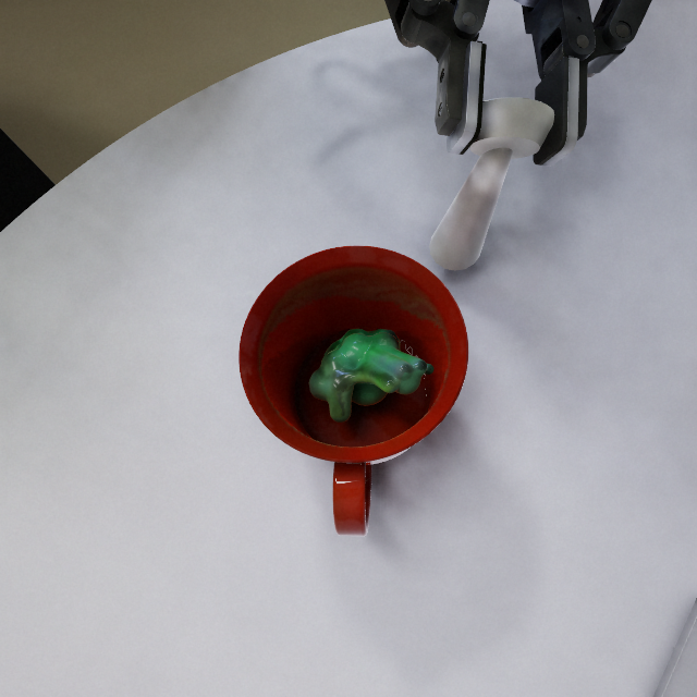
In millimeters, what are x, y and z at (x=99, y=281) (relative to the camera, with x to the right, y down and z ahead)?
(-151, -41, 303)

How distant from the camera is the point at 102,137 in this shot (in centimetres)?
131.7

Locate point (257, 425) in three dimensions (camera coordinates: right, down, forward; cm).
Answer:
(-4.8, 4.0, 26.2)

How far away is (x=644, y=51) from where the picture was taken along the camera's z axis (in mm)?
329

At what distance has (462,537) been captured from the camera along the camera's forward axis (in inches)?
9.23

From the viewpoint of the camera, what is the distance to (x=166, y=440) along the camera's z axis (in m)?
0.264

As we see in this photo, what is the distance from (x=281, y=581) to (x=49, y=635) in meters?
0.112

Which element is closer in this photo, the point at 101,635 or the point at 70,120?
the point at 101,635

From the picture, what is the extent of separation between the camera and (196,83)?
1.356 m

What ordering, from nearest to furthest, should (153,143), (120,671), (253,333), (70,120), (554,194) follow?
(253,333)
(120,671)
(554,194)
(153,143)
(70,120)

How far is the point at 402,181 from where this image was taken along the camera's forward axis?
1.014ft

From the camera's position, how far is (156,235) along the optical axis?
31.1 centimetres

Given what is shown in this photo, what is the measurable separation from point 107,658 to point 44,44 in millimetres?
1794

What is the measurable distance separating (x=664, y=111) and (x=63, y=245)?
1.263ft

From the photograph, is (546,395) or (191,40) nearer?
(546,395)

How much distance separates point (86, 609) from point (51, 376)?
0.411 ft

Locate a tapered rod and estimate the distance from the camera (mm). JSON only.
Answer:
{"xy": [466, 236], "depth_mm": 250}

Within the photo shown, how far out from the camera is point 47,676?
9.02 inches
